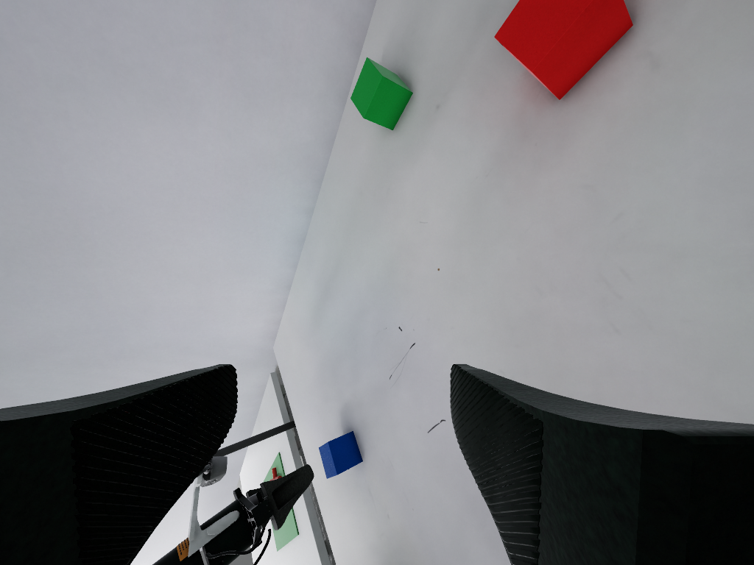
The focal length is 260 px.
Relative to the camera, the green cube at pixel (390, 98) sits at a depth of 32.2 centimetres.
The gap between the jaw tips and the blue cube at pixel (339, 458) is about 42.1 centimetres.
In this image, the green cube at pixel (390, 98) sits on the gripper's right.
To be level with the red cube at pixel (571, 42), the gripper must still advance 8.4 centimetres.
The side-to-side move that centers the gripper on the red cube at pixel (571, 42) is 13.4 centimetres to the right.
To point right at the surface at (604, 291), I need to shift 17.3 centimetres to the right and 2.9 centimetres up.
The surface at (585, 30) lies ahead of the gripper tips, along the gripper axis, by 8.1 centimetres.
